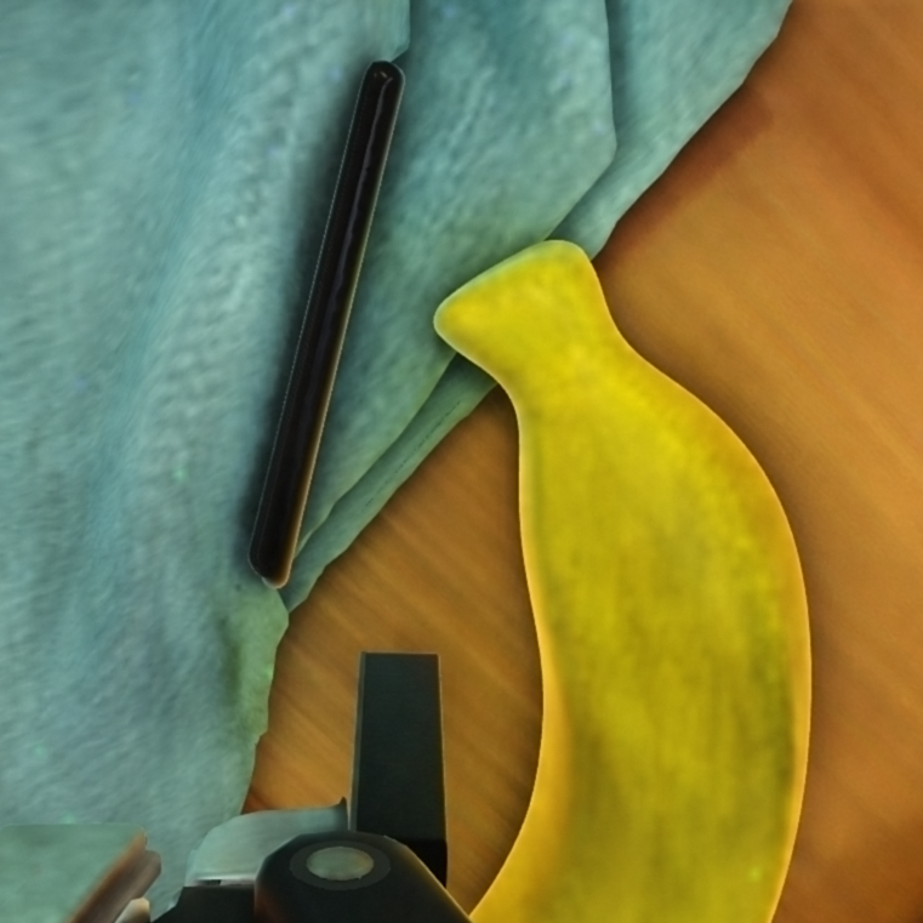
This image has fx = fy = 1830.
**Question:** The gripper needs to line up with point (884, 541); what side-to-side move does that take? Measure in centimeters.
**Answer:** Right 2.4 cm

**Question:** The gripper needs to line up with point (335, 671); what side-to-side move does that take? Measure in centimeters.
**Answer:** Left 3.5 cm

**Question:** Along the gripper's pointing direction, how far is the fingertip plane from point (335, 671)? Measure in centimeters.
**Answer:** 2.9 cm

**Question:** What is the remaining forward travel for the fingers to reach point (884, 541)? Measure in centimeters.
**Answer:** 2.9 cm

